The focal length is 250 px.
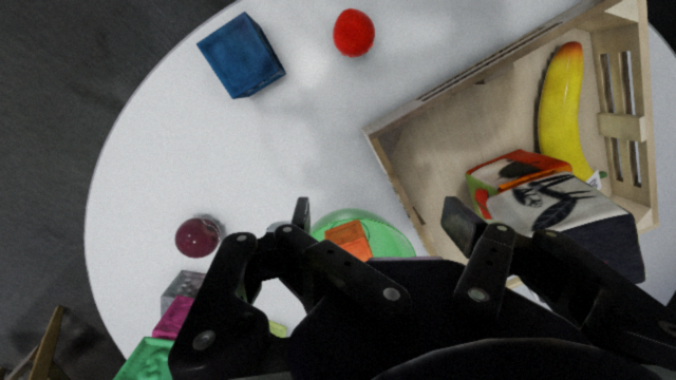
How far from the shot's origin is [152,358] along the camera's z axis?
26.7cm

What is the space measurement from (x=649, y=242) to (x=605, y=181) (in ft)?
0.548

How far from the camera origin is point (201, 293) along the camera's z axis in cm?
7.7

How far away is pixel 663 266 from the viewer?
1.396 ft

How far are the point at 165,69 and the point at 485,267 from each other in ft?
1.149

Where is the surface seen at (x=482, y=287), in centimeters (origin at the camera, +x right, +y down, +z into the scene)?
(4.4, 3.0, 7.6)

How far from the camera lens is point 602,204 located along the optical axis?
0.627 feet

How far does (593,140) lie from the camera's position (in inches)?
12.94

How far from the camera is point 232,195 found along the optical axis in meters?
0.340

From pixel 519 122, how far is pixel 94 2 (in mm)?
1296

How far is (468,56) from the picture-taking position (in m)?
0.288

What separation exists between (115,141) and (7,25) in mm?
1137

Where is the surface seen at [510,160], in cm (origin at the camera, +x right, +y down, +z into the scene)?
(21.1, -3.5, 30.5)

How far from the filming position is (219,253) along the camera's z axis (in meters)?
0.095

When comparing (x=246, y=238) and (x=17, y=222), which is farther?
(x=17, y=222)
